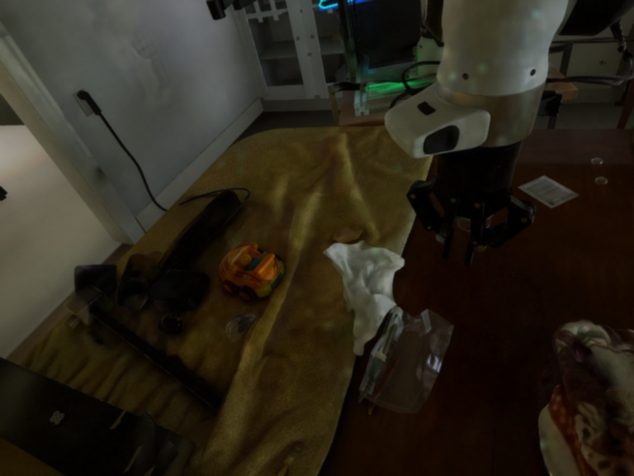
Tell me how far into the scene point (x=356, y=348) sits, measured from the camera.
531 mm
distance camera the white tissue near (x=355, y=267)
611 mm
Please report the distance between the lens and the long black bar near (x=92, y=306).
682 mm
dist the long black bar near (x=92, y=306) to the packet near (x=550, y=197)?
863 mm
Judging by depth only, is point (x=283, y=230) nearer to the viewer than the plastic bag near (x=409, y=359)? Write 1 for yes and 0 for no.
0
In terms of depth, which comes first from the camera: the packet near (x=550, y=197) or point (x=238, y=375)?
Point (x=238, y=375)
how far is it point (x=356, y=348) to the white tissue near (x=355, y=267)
135 mm
